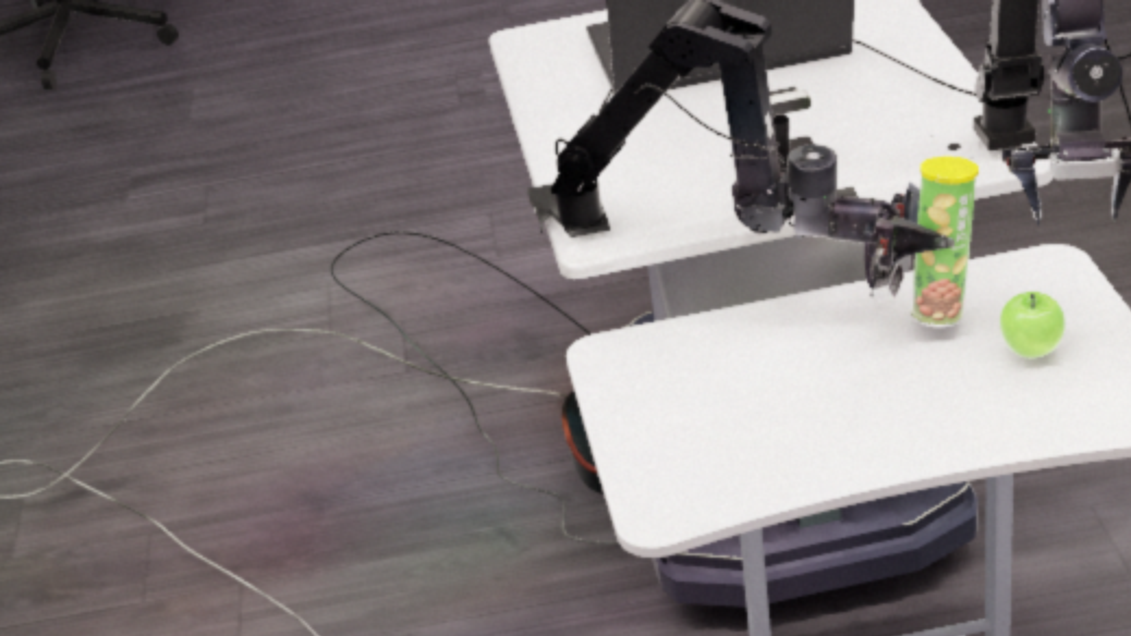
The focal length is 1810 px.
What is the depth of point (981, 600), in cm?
289.7
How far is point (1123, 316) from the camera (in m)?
2.33
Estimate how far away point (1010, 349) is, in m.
2.30
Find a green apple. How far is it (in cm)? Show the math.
Pixel: (1025, 312)
Opposite edges: (1000, 324), (1065, 324)
Apparent span = 1065 - 1000 = 65 px
Real span ≈ 7.8 cm
Depth = focal length * real span / apparent span = 1810 * 7.8 / 65 = 217.2 cm
